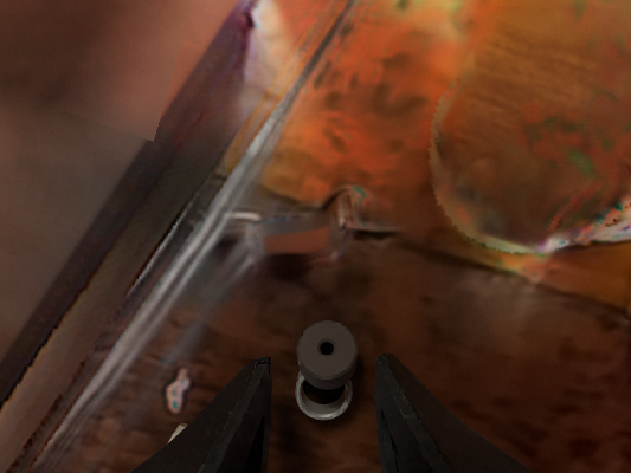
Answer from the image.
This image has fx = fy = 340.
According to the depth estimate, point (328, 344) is 0.101 meters from the camera.
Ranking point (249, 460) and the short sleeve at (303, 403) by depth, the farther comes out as the short sleeve at (303, 403).
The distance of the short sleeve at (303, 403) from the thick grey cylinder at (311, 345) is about 0.021 meters.
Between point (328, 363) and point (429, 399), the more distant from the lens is point (328, 363).
